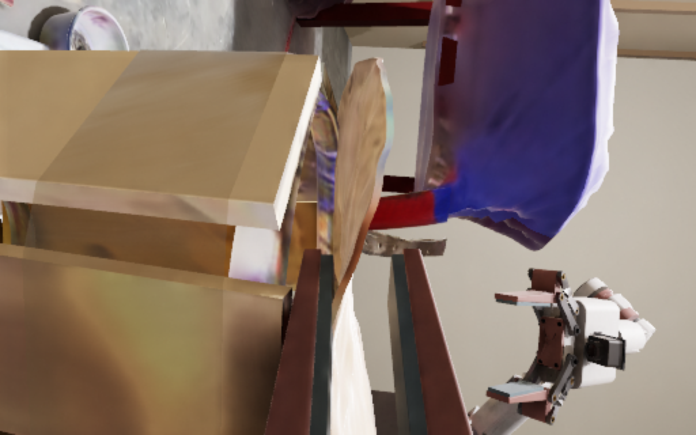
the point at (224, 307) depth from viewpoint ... 4.1 inches
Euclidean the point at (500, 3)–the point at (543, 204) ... 14.0 inches
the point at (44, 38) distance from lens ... 16.3 inches
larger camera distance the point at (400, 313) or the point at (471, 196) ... the point at (471, 196)
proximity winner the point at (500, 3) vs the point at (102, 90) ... the point at (102, 90)
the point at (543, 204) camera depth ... 29.3 inches
